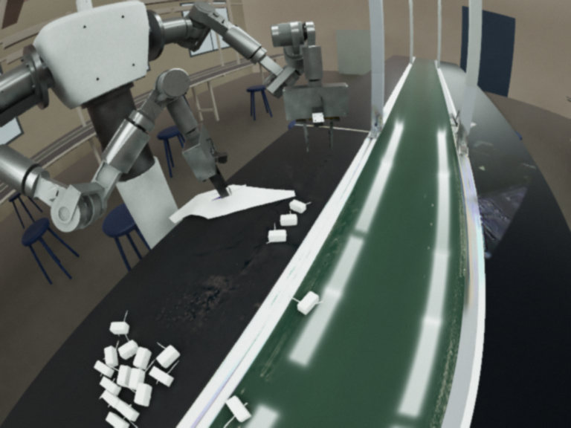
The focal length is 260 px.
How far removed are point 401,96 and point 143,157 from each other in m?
1.51

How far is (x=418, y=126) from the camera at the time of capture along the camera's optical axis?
104.0cm

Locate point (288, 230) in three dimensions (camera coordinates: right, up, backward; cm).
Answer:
(0.8, -3.9, -61.4)

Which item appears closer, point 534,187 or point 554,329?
point 554,329

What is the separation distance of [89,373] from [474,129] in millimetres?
1629

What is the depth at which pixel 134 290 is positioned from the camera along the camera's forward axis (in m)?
0.51

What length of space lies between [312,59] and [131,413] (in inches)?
31.57

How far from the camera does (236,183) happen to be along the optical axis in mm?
808

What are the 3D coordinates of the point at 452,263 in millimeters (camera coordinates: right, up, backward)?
(353, -105, -472)

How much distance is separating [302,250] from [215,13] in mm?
825

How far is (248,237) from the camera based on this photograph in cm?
61.1

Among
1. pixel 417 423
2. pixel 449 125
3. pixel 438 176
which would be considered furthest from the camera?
pixel 449 125

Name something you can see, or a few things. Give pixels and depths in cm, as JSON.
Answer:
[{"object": "flat white sheet", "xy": [241, 202], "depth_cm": 71.9}, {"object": "white belt rail", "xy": [261, 317], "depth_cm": 44.1}, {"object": "white block", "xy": [123, 351], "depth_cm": 37.4}]

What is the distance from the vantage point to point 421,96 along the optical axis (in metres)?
1.46

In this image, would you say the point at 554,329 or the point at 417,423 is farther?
the point at 554,329

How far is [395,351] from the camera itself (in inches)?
14.17

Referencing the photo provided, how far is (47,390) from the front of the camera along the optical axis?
297 mm

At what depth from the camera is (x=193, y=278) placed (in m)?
0.53
